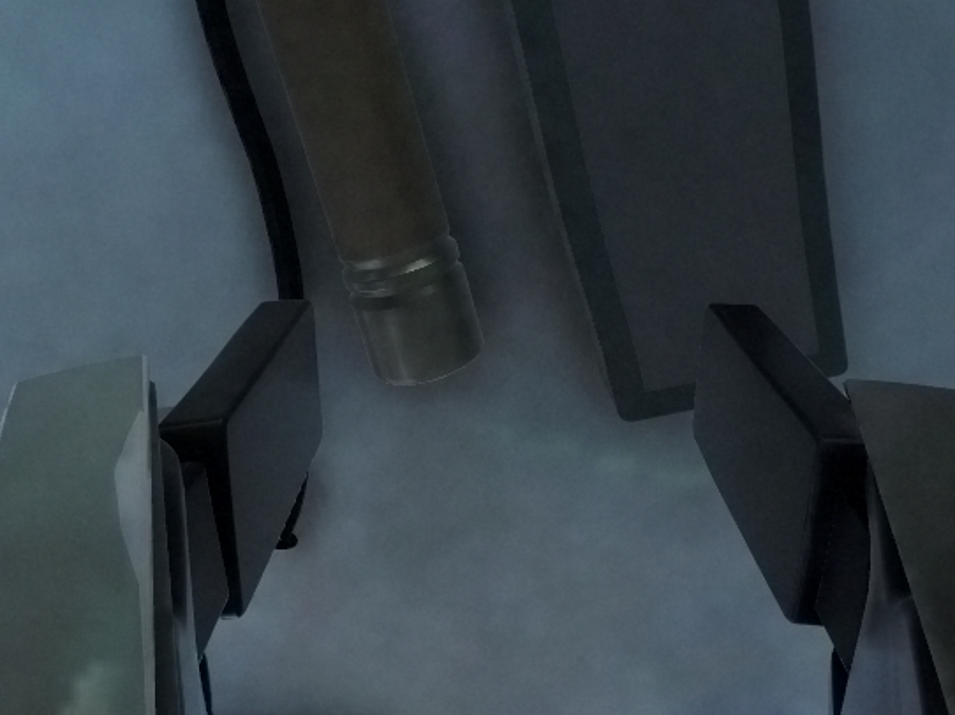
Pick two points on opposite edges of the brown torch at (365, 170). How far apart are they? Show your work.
Physical size ≈ 2.4 cm
Opposite edges: (316, 186), (427, 151)
Apparent size = √((427 − 316)² + (186 − 151)²) = 116 px
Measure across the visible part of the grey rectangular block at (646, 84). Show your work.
Physical size ≈ 5.4 cm
Opposite edges: (528, 112), (813, 45)
Apparent size = √((813 − 528)² + (112 − 45)²) = 293 px
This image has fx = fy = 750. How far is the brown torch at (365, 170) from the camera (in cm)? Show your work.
Distance = focal length × physical size ÷ apparent size = 750 × 2.4 ÷ 116 = 15.5 cm
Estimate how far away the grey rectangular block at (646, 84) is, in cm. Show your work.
Distance = focal length × physical size ÷ apparent size = 750 × 5.4 ÷ 293 = 13.8 cm
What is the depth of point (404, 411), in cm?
19.7
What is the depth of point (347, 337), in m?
0.190
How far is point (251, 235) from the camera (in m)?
0.181
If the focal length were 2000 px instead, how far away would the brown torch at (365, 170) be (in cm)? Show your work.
Distance = focal length × physical size ÷ apparent size = 2000 × 2.4 ÷ 116 = 41.4 cm
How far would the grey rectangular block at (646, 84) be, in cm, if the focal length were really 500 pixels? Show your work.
Distance = focal length × physical size ÷ apparent size = 500 × 5.4 ÷ 293 = 9.2 cm
